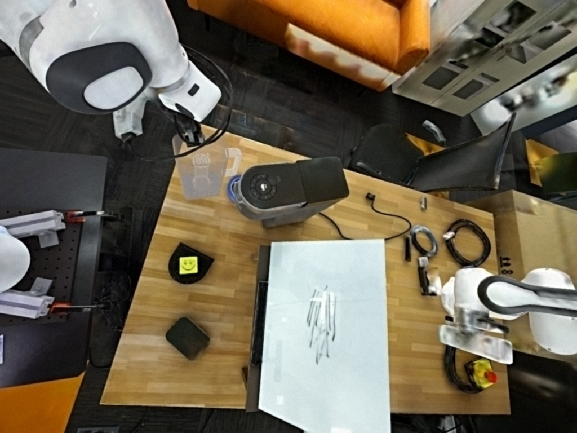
Q: How much distance lies between the yellow emergency stop button at pixel <479, 378> and the coffee machine at pixel <321, 186>, point to point? Answer in metres.
A: 1.050 meters
Q: Can you tell if the chair at pixel <398, 155> is more than 1 meter away from the camera? True or false?
A: true
Q: Where along the depth axis is the dark stand at pixel <263, 260>, counting from the camera? Answer in metres.
A: 0.650 meters
Q: So which is further, the coffee machine at pixel <321, 186> or the spot at <19, 145>?
A: the spot at <19, 145>
Q: Length of the straight line joining the chair at pixel <398, 155> and the dark stand at pixel <263, 260>? Answer in metres.
A: 1.259 meters
Q: So which is further, the yellow emergency stop button at pixel <479, 378> or the whiteboard at pixel <323, 358>?
A: the yellow emergency stop button
